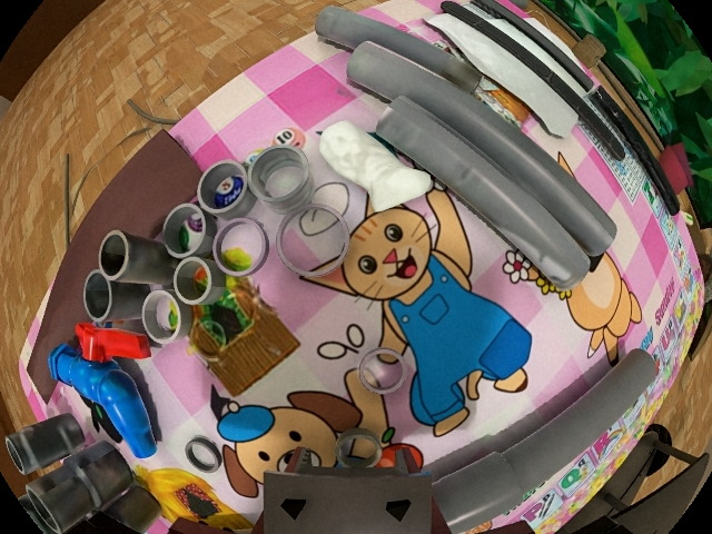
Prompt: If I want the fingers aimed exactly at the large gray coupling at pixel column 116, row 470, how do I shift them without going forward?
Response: Move 0.173 m to the left and 0.052 m down.

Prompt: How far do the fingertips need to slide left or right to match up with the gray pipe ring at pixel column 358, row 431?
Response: My estimate is 0.003 m to the right.

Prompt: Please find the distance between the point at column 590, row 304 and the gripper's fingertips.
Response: roughly 0.173 m

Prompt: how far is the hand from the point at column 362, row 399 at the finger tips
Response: 0.035 m from the fingertips.

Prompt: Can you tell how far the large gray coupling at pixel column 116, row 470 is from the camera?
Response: Looks like 0.114 m.

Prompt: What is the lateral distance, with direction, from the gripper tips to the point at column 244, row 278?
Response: It comes to 0.058 m to the left.

